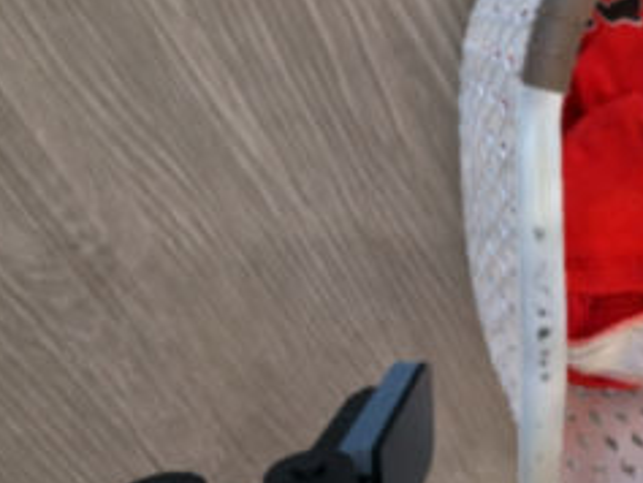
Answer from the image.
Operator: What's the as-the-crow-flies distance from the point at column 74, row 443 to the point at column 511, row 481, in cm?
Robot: 19.9 centimetres
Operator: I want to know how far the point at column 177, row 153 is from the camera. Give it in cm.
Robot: 29.6 centimetres
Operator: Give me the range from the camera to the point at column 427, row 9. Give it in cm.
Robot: 28.0 centimetres
